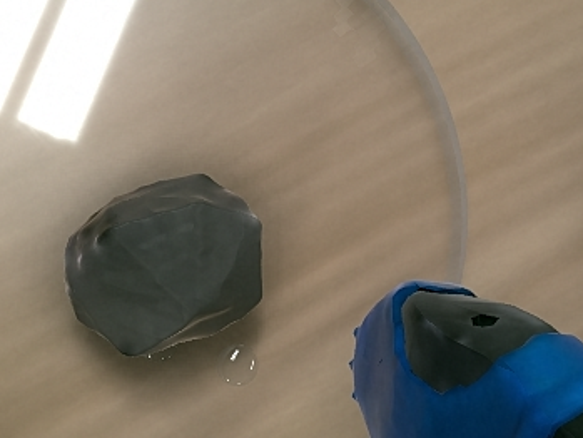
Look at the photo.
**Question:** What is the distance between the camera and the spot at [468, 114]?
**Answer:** Around 7.1 inches.

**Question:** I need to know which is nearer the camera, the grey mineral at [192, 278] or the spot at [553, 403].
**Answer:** Looks like the spot at [553, 403].

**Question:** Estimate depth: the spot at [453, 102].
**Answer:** It's roughly 7.1 inches from the lens.

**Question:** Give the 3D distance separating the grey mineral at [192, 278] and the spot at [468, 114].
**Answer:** About 1.9 inches.

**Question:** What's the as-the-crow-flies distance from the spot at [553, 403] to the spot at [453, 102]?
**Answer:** It's about 3.8 inches.

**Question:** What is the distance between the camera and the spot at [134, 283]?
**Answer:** About 6.2 inches.

